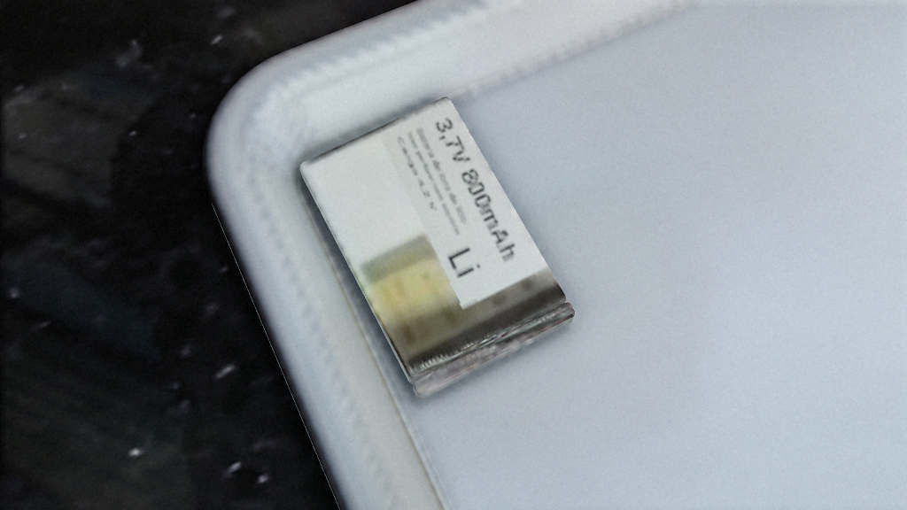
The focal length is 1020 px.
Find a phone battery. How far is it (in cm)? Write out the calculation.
Pixel: (424, 167)
Edge pixels: (378, 127), (498, 360)
Size in the image = √((498 - 378)² + (360 - 127)²) = 262 px
Actual size ≈ 5.3 cm
Distance = focal length × actual size / size in the image = 1020 × 5.3 / 262 = 20.6 cm
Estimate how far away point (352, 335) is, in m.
0.192
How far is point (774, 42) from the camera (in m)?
0.220
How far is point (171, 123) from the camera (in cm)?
21.5
